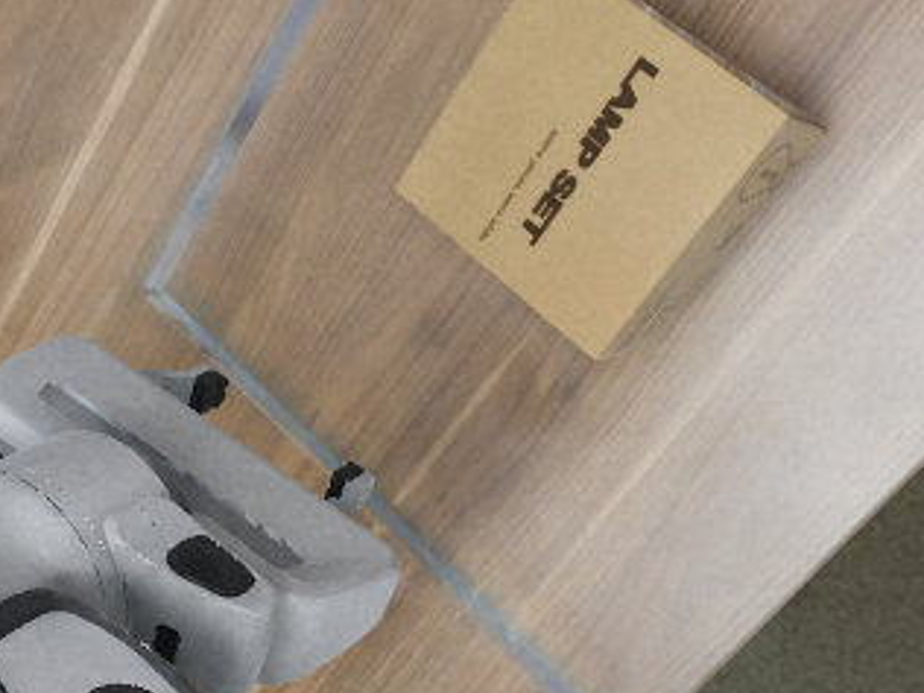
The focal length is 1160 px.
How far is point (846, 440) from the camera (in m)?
0.642
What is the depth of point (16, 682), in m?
0.339
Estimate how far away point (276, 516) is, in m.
0.486
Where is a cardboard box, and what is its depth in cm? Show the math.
Pixel: (633, 153)
Edges: (465, 73), (724, 253)
Span in pixels = sqrt((724 - 465)^2 + (253 - 73)^2) = 315 px
Actual span ≈ 16.8 cm
Depth = focal length * actual span / span in pixels = 1160 * 16.8 / 315 = 61.9 cm
